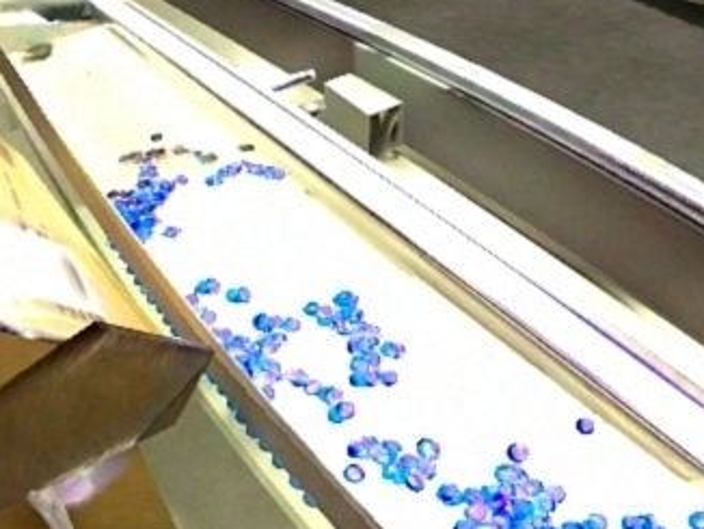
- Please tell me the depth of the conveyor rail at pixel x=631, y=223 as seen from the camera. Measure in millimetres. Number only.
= 606
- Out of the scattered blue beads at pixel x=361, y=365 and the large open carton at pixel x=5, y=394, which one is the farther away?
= scattered blue beads
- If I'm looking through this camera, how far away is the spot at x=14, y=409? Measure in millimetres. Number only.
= 259
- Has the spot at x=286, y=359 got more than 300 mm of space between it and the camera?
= yes
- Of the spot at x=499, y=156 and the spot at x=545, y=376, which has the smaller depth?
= spot at x=545, y=376
